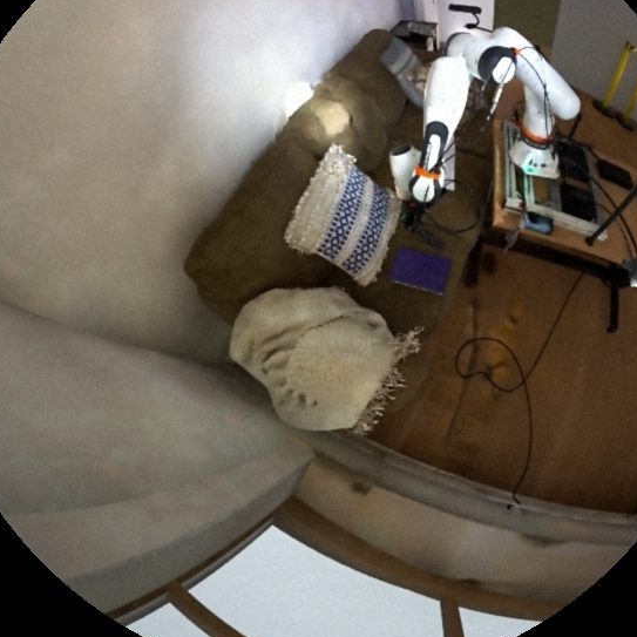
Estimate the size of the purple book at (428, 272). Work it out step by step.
Physical size ≈ 22.7 cm
Endpoints: (394, 264), (448, 277)
Size in the image = √((448 - 394)² + (277 - 264)²) = 56 px
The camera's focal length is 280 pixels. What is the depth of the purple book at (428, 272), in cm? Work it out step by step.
Depth = focal length · physical size / size in the image = 280 · 22.7 / 56 = 113.5 cm
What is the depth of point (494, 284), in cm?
144.3
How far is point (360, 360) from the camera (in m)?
0.775
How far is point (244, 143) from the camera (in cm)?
109.5
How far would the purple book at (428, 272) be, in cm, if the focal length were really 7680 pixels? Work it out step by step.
Depth = focal length · physical size / size in the image = 7680 · 22.7 / 56 = 3113.1 cm
